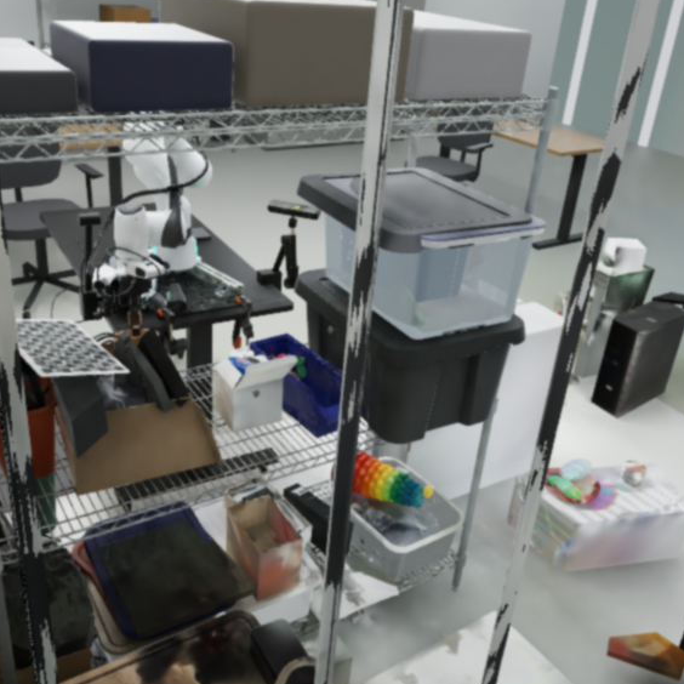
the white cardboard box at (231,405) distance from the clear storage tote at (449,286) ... 0.62 m.
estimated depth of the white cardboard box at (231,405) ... 1.95 m.
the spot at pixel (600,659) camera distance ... 2.36 m.
